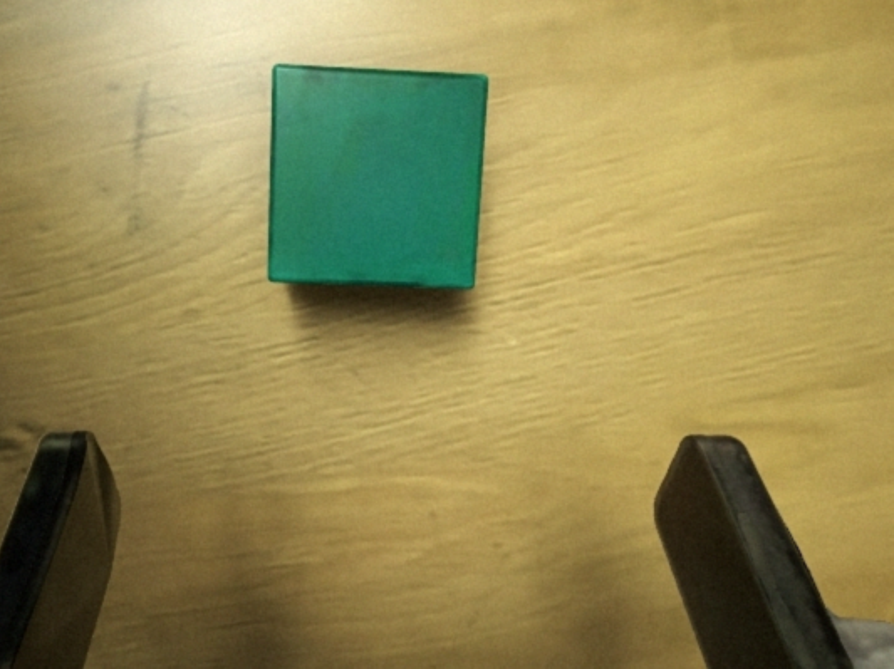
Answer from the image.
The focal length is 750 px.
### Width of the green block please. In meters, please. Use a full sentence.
From the image, the width of the green block is estimated at 0.049 m.

